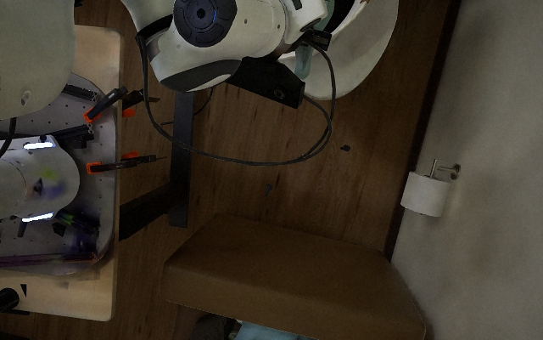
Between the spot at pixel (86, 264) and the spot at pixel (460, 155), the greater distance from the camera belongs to the spot at pixel (460, 155).
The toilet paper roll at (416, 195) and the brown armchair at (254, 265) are 51.0 cm apart.
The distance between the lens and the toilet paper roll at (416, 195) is 110.7 cm.
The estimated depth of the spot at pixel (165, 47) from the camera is 46.0 cm.
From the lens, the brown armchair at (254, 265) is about 113.0 cm away.
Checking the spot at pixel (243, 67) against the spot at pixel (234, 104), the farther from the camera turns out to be the spot at pixel (234, 104).
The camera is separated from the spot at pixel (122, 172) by 171.9 cm.
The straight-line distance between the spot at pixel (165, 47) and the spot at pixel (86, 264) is 64.9 cm.
